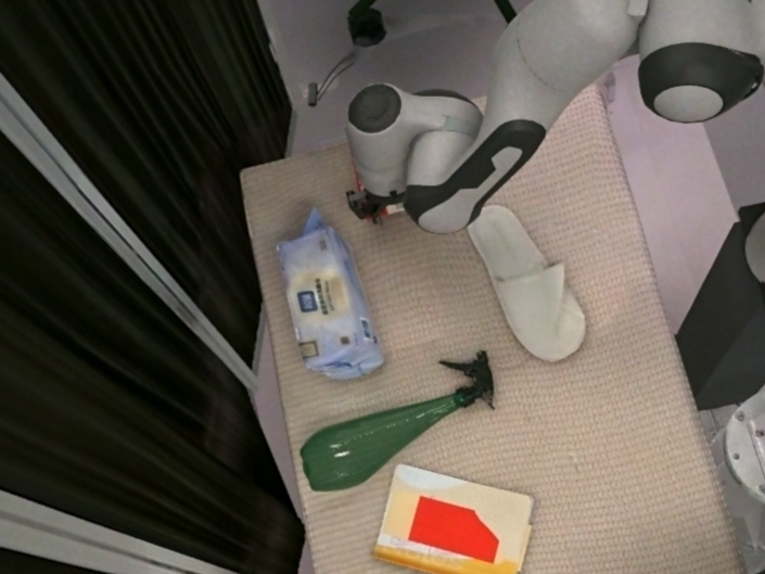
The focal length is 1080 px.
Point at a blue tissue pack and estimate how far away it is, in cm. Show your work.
Pixel: (314, 258)
Edges: (305, 226), (349, 377)
Size in the image = sqrt((349 - 305)^2 + (377 - 226)^2) = 157 px
Actual size ≈ 23.4 cm
Distance from the camera = focal length * actual size / size in the image = 1080 * 23.4 / 157 = 161.0 cm
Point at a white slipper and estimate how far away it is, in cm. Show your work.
Pixel: (552, 307)
Edges: (497, 205), (564, 358)
Size in the image = sqrt((564 - 497)^2 + (358 - 205)^2) = 167 px
Actual size ≈ 26.8 cm
Distance from the camera = focal length * actual size / size in the image = 1080 * 26.8 / 167 = 173.3 cm
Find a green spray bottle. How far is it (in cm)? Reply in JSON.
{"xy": [347, 459], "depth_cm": 152.1}
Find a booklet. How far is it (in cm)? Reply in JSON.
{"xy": [508, 508], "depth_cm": 155.8}
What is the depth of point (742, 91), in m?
1.072
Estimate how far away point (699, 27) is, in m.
1.050
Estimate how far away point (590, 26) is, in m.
1.092
